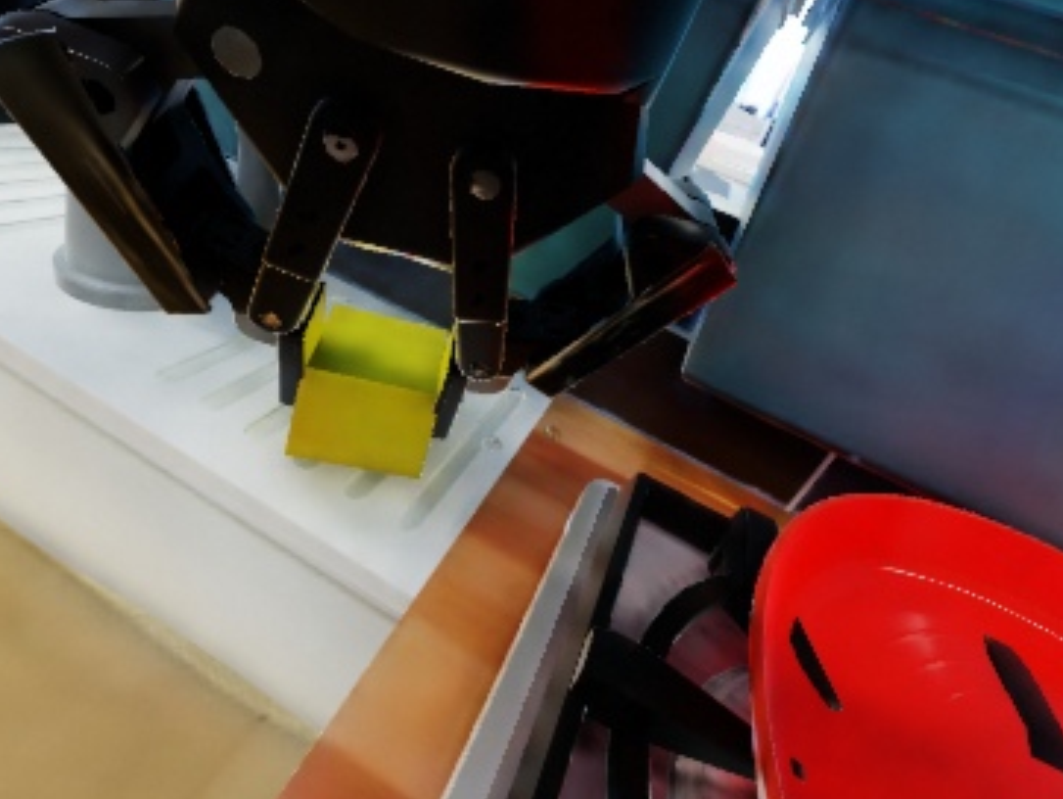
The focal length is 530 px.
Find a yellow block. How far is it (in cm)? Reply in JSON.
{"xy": [345, 380], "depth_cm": 15.4}
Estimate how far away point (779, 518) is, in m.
0.21
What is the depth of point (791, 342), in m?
0.16
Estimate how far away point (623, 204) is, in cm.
11.1
